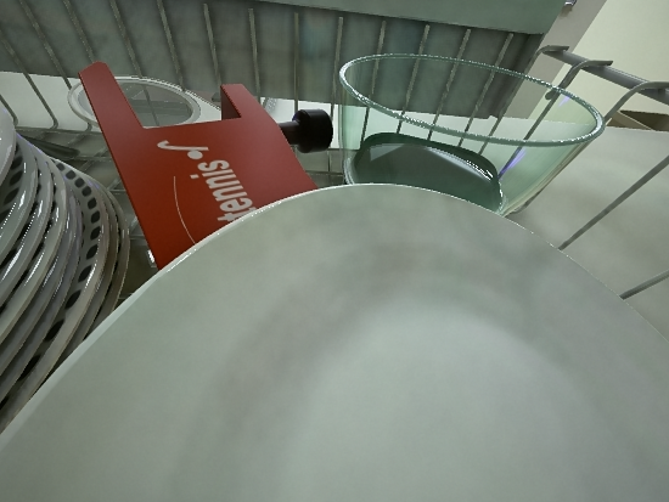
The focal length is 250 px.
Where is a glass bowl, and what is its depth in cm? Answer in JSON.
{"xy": [445, 119], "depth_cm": 22.6}
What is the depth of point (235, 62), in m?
0.230
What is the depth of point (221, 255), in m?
0.063
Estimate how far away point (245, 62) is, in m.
0.230
